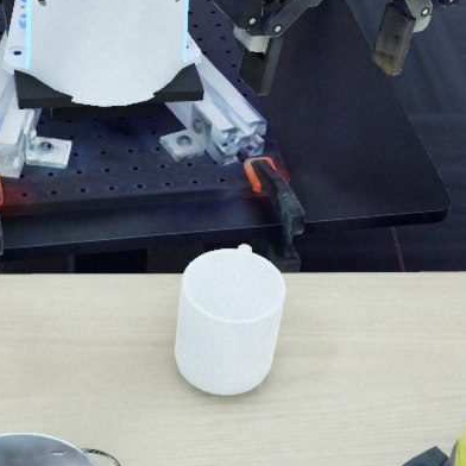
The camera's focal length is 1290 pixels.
Measured end to end, the white mug is approximately 11.0 centimeters.
Measured across, the white mug comes to 7.6 centimeters.
The estimated depth of the white mug from the camera is 103.6 centimeters.
Looking through the camera, the silver metal container is about 89.6 centimeters away.
